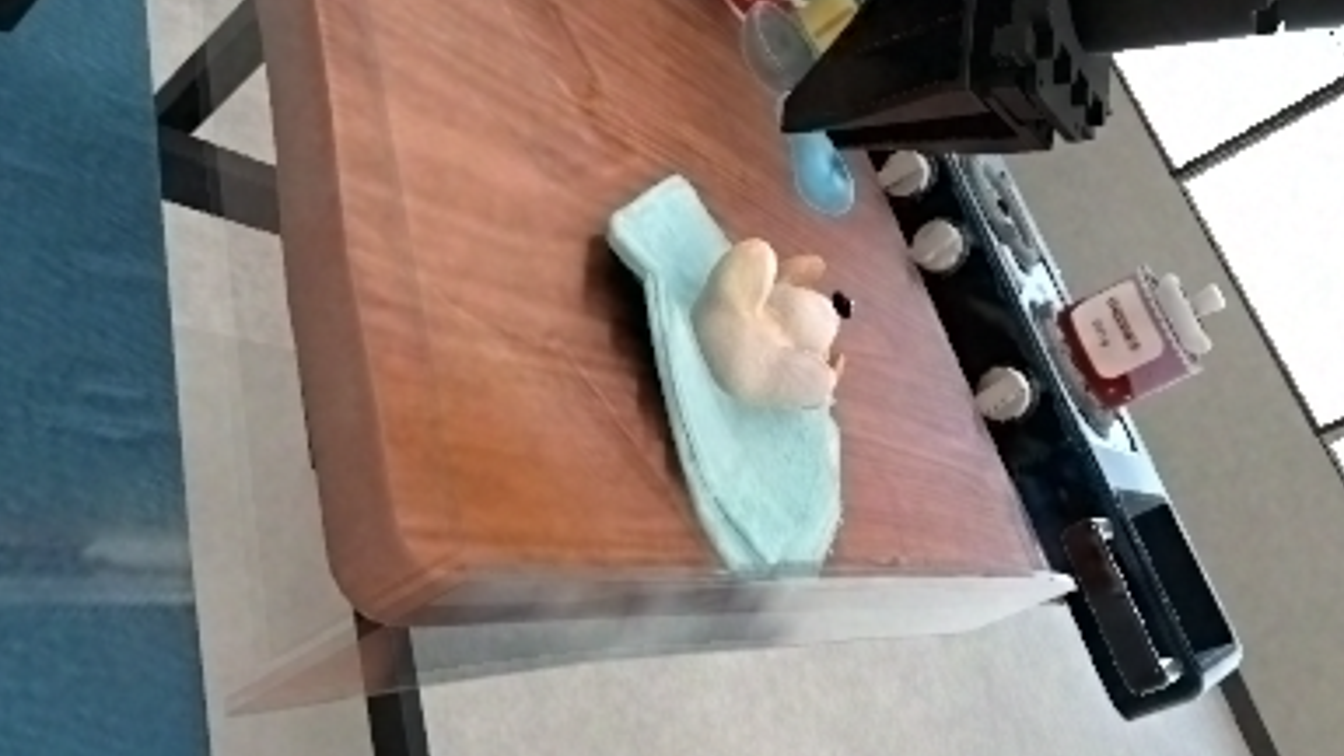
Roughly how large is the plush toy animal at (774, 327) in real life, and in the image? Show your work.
Physical size ≈ 4.4 cm
Edge pixels: (693, 304), (828, 343)
Size in pixels = √((828 - 693)² + (343 - 304)²) = 141 px
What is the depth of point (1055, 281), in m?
0.669
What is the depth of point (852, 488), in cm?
35.9
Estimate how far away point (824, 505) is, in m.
0.324
